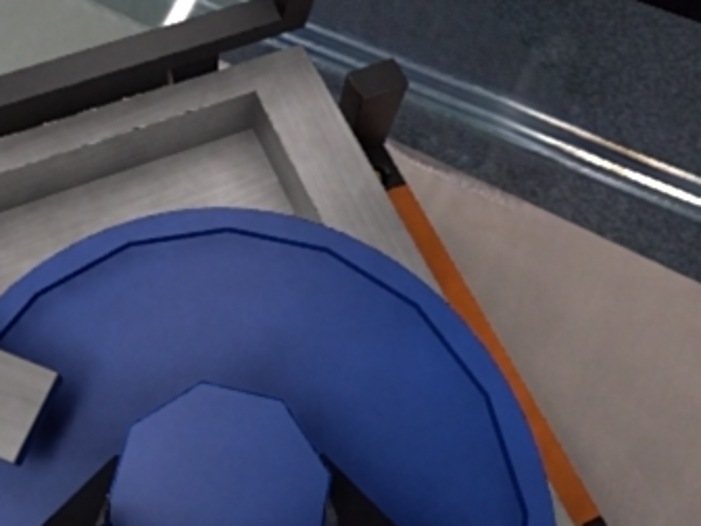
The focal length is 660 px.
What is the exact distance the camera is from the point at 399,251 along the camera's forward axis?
19.7cm

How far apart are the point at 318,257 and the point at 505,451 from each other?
1.18 inches

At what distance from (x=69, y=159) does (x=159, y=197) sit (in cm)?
3.2

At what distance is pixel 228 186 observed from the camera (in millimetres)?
220

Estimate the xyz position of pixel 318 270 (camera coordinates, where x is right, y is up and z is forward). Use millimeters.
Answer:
(-4, -1, 83)

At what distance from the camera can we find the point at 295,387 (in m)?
0.077

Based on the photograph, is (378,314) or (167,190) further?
(167,190)

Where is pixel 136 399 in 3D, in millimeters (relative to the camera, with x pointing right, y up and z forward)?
(-24, -16, 73)

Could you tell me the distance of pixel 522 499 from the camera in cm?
7.6

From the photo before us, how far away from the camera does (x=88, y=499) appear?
0.054m

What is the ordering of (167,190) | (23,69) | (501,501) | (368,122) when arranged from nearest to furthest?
(501,501)
(23,69)
(167,190)
(368,122)

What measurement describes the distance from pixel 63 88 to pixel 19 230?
0.051 meters

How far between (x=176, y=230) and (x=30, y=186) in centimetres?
14.4

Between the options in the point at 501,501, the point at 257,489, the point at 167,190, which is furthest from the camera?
the point at 167,190

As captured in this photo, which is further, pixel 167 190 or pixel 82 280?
pixel 167 190

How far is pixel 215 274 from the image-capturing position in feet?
0.264

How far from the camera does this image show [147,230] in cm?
7.9

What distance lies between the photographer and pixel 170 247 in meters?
0.081

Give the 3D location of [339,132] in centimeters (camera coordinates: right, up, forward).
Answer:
(-0.4, 4.1, 20.9)

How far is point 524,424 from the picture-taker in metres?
0.078

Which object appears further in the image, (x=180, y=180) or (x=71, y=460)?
(x=180, y=180)
